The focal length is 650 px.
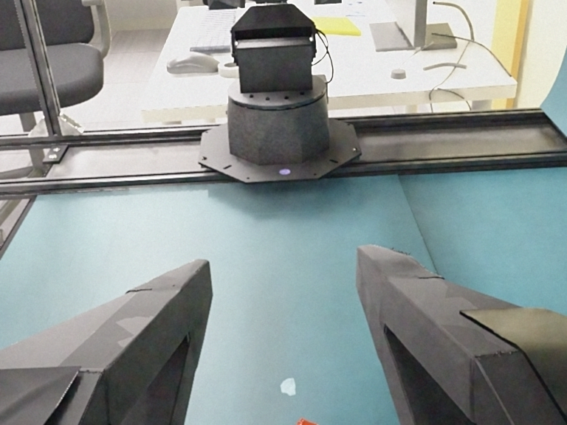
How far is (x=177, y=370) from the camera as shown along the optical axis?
0.139 m

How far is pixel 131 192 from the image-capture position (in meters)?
0.819

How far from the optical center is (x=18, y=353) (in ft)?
0.330

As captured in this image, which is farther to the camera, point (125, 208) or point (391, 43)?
point (391, 43)

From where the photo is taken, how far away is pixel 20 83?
6.423 ft

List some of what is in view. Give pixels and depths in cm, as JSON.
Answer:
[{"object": "mouse", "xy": [194, 64], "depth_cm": 123.2}]

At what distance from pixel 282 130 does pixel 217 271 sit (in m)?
0.197

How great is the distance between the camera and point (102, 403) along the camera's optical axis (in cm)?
9.2

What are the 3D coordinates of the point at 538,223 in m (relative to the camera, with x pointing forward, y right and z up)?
(0.724, 0.284, -0.012)

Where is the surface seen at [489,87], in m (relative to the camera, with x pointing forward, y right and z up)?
(1.139, 0.361, 0.219)

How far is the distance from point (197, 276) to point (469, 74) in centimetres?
112.6

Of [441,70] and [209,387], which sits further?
[441,70]

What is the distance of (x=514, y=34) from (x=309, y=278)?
4.377 ft

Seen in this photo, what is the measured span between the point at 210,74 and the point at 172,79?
0.072 m

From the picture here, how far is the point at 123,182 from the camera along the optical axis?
819 mm

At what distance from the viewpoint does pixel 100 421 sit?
3.58 inches

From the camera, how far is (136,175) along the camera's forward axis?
32.75 inches

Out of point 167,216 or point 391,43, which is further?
point 391,43
